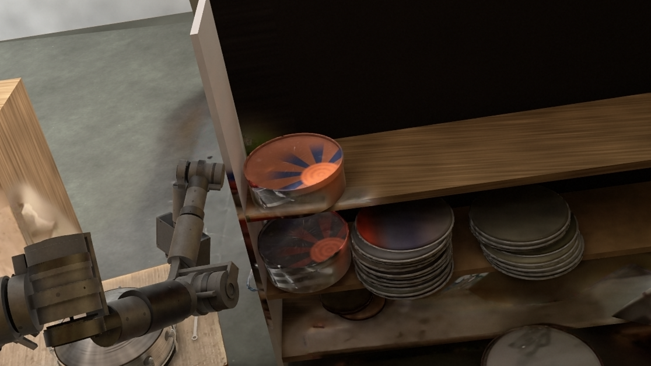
- The round orange container at (286, 164) width in centimetres? Roughly is fine. Reply in plain English.
- 23 cm, roughly.
- Checking: how far is the round orange container at (286, 164) from my camera right now in centimetres? Roughly is fine. Reply in plain English.
- 195 cm.
